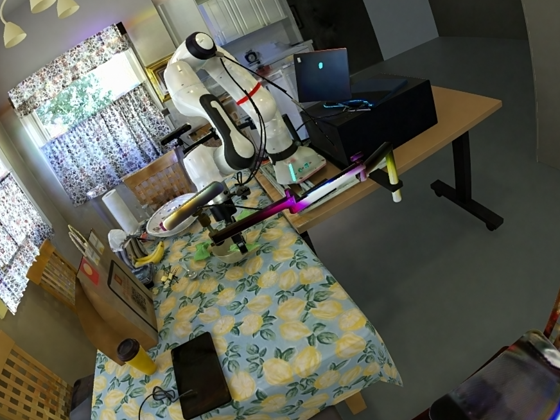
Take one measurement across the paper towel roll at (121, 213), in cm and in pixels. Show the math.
Real size ≈ 28.6 cm
Edges: (107, 192), (135, 233)
Size in pixels = √((135 - 107)² + (233 - 192)²) = 50 px
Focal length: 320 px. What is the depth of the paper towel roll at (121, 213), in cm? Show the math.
Distance = focal length × real size / size in pixels = 320 × 28.6 / 50 = 183.0 cm
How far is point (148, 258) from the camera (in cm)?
140.8
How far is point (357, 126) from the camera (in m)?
1.151
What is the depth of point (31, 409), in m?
0.908
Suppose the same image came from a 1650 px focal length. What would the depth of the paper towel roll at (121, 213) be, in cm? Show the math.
Distance = focal length × real size / size in pixels = 1650 × 28.6 / 50 = 943.8 cm
